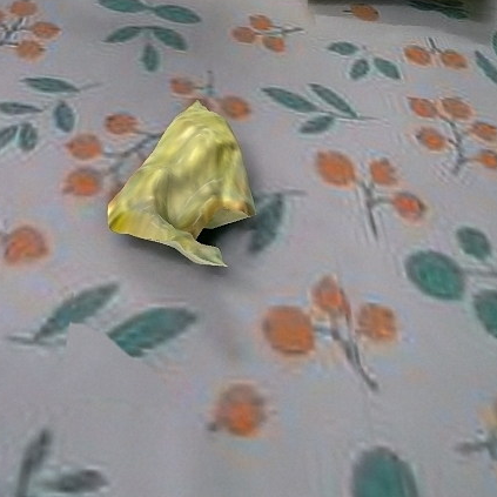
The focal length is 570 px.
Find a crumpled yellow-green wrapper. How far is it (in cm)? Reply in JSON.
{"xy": [173, 212], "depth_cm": 29.5}
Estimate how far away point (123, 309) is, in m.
0.280
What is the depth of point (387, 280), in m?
0.316
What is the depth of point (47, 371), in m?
0.255
